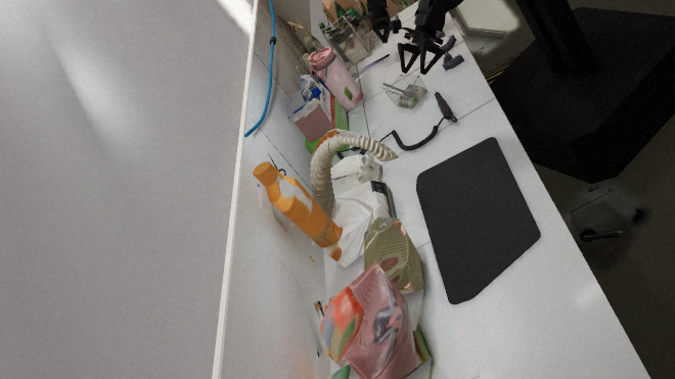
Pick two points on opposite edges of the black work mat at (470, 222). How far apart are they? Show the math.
Actual size ≈ 25.6 cm
Endpoints: (430, 242), (523, 198)
Size in the image = √((523 - 430)² + (242 - 198)²) = 103 px
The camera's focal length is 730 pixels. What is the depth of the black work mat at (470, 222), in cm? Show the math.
Depth = focal length × actual size / size in the image = 730 × 25.6 / 103 = 181.4 cm
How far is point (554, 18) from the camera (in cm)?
239.2
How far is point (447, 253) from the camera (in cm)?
177.3
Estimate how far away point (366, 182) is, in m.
2.059
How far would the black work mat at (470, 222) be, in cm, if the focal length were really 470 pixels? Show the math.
Depth = focal length × actual size / size in the image = 470 × 25.6 / 103 = 116.8 cm
